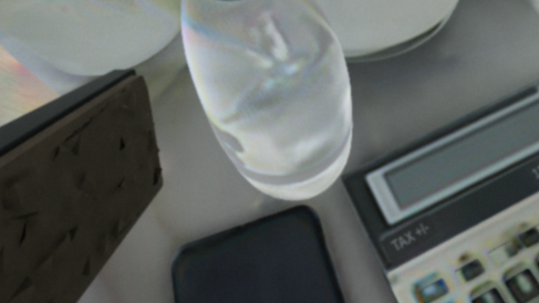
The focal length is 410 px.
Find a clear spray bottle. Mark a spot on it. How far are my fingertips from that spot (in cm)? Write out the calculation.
Where the fingertips would meet: at (352, 130), depth: about 8.1 cm
Clear spray bottle: at (293, 143), depth: about 16.8 cm
Forward = object depth - fingertip depth = 16.8 - 8.1 = 8.7 cm
Right of the fingertips: about -1.9 cm
Down from the fingertips: about 1.3 cm
Straight-line distance = sqrt(forward^2 + right^2 + down^2) = sqrt(8.7^2 + (-1.9)^2 + 1.3^2) = 9.0 cm
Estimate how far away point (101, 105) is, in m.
0.065
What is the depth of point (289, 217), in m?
0.222
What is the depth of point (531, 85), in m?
0.230
